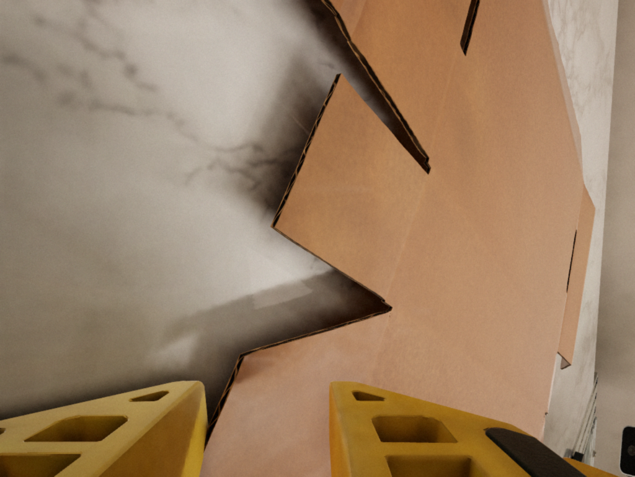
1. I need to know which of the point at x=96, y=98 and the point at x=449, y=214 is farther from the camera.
point at x=449, y=214
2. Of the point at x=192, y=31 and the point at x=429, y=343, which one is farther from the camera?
point at x=429, y=343
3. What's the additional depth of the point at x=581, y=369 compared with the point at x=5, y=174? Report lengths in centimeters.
50.5
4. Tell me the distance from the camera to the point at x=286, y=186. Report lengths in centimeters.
11.3
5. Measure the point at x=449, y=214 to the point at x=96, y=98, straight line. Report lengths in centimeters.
11.7
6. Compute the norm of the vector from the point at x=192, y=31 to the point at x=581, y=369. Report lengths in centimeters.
65.7
